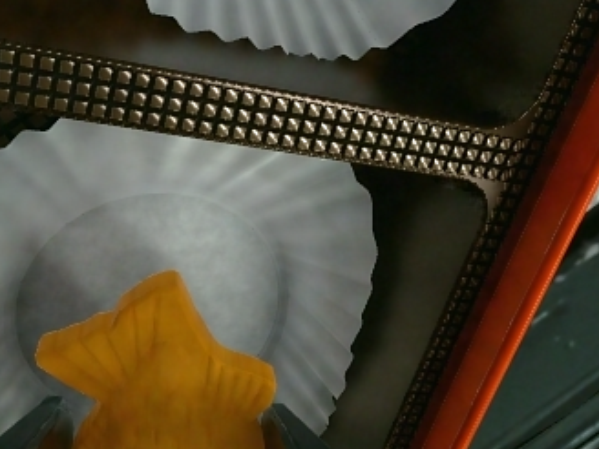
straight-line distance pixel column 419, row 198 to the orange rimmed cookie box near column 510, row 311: 28 mm.
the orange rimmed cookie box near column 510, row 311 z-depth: 128 mm.
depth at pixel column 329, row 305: 162 mm.
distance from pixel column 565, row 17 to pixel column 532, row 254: 35 mm.
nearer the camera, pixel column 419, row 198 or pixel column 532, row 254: Pixel column 532, row 254.
